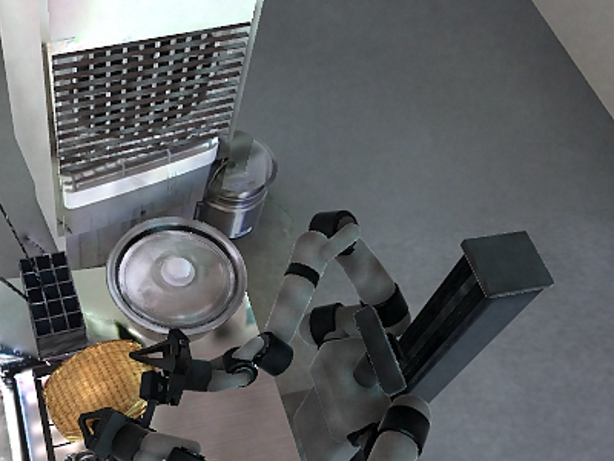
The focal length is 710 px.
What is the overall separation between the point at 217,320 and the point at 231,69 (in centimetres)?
85.2

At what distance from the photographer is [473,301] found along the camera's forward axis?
47.43 inches

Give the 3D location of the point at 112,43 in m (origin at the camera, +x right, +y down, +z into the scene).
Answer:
(-0.441, -0.423, 1.616)

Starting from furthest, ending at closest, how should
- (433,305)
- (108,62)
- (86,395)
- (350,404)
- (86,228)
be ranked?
1. (86,228)
2. (108,62)
3. (350,404)
4. (433,305)
5. (86,395)

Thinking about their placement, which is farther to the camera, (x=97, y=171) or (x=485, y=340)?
(x=97, y=171)

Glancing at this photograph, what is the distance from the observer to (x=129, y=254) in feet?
4.650

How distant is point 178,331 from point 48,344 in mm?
258

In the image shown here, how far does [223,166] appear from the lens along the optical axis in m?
2.209

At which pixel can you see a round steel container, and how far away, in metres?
[198,229], 1.489 metres

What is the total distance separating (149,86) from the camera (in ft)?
6.192

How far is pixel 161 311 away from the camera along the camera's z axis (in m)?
1.347

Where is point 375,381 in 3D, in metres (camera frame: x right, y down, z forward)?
(0.137, 0.304, 1.415)

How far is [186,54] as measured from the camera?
5.799 ft

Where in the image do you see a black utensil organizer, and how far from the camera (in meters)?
(56, 274), 1.380 meters

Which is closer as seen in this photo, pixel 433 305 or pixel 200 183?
pixel 433 305

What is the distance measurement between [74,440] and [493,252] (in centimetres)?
75.9

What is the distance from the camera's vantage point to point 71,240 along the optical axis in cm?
221.7

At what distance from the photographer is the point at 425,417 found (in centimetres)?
131.7

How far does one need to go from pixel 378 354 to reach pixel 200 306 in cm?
35.7
